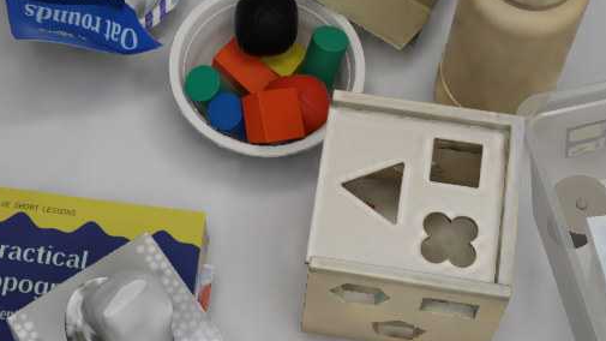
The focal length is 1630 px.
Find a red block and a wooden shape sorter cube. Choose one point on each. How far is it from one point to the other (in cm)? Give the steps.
Red block: at (281, 106), depth ~ 125.6 cm
Wooden shape sorter cube: at (399, 275), depth ~ 112.4 cm
Gap across the image ~ 13.7 cm
Depth gap = 125.6 - 112.4 = 13.2 cm
Distance = sqrt(gap across the image**2 + depth gap**2) = sqrt(13.7**2 + 13.2**2) = 19.0 cm
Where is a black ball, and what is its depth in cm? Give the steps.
Location: (264, 33)
Opposite edges: (234, 22), (298, 22)
Apparent span = 298 - 234 = 64 px
Physical span ~ 5.1 cm
Depth = focal length * physical span / apparent span = 1630 * 5.1 / 64 = 129.9 cm
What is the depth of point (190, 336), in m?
1.075
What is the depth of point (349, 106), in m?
1.190
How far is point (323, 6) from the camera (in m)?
1.314
